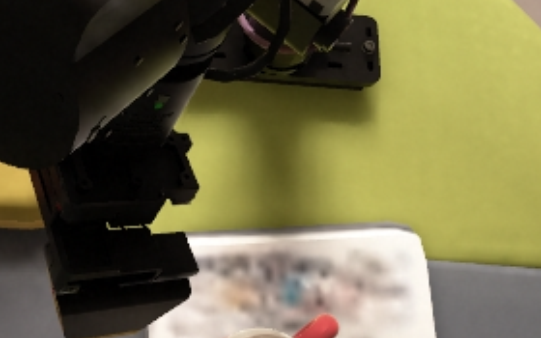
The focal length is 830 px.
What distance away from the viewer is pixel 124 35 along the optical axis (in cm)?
22.5

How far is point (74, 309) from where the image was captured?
1.063ft

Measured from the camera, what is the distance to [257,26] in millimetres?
718

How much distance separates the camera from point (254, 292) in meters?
0.709

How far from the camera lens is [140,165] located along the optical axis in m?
0.339

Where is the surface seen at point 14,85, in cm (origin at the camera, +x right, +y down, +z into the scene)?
(-6.8, -2.2, 21.8)

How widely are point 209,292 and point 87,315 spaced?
370mm

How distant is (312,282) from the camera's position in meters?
0.725

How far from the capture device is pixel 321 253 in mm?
735

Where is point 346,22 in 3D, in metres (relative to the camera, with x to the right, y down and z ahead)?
(0.059, -0.115, 0.655)

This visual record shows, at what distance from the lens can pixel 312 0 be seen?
0.616 m

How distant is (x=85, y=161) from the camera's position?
0.327m

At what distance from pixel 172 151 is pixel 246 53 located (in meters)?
0.415

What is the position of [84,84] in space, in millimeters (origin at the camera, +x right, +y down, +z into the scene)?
(-48, -22, 212)
